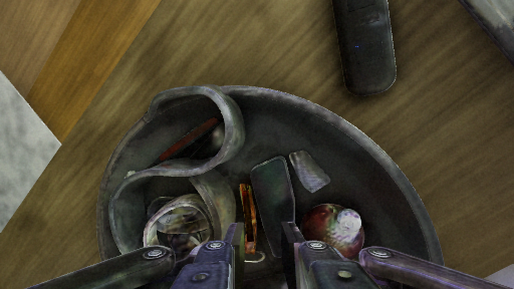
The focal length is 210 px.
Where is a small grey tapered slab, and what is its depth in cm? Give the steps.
Position in the image: (306, 169)
Edges: (292, 152), (321, 187)
Span in the image = sqrt((321 - 292)^2 + (187 - 152)^2) = 45 px
True span ≈ 3.7 cm
Depth = focal length * true span / span in the image = 210 * 3.7 / 45 = 17.3 cm
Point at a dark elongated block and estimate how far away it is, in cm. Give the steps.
Position in the image: (266, 189)
Edges: (259, 212), (295, 203)
Span in the image = sqrt((295 - 259)^2 + (212 - 203)^2) = 37 px
True span ≈ 3.1 cm
Depth = focal length * true span / span in the image = 210 * 3.1 / 37 = 17.6 cm
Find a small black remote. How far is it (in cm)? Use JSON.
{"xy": [357, 45], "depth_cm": 15.1}
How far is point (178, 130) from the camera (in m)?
0.19
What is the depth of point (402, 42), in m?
0.16
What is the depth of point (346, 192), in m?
0.16
